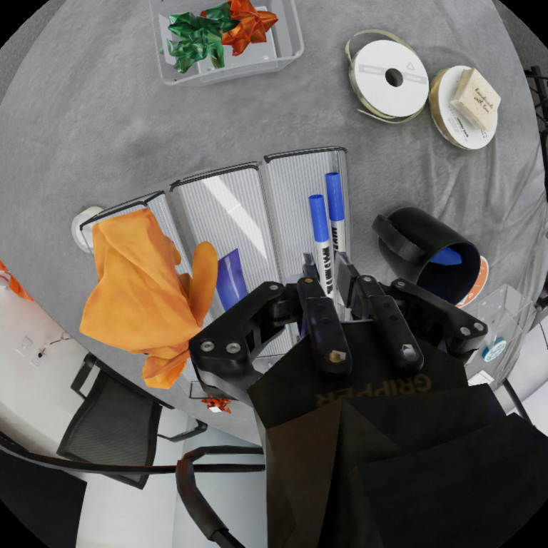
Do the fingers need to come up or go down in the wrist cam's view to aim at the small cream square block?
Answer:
Camera frame says up.
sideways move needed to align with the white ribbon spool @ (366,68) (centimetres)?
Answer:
Estimate: 4.8cm right.
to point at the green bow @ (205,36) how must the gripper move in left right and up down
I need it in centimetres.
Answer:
8.5cm left and 17.3cm up, then it's aligned.
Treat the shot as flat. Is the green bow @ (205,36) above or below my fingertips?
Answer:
The green bow @ (205,36) appears above the fingertips in the shot.
